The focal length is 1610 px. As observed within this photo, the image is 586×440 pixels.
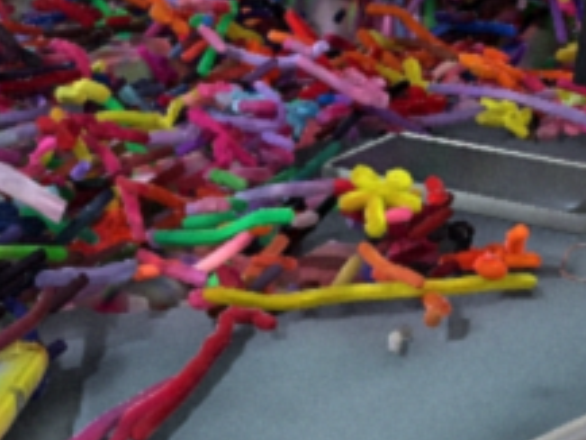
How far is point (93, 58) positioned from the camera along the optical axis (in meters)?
0.98

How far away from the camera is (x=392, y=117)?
3.129 ft

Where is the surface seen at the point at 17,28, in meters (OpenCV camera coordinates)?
(-0.150, -0.104, 0.876)

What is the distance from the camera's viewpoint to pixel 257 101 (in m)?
0.86

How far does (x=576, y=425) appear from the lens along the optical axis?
1.998 ft

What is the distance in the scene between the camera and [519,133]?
95.9 cm

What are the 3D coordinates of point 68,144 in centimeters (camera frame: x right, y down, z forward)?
(-10.5, -3.6, 75.6)

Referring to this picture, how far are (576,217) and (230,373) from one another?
23.0 centimetres

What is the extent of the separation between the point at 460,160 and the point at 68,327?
0.929ft

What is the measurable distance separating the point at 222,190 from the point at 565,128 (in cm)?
24.9

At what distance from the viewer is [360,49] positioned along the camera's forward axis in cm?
105.5

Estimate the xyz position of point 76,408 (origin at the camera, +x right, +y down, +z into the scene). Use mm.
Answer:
(-84, 74, 625)

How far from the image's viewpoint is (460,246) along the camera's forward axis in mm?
750

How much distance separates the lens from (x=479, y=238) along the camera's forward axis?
31.74 inches

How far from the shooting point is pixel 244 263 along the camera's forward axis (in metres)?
0.75
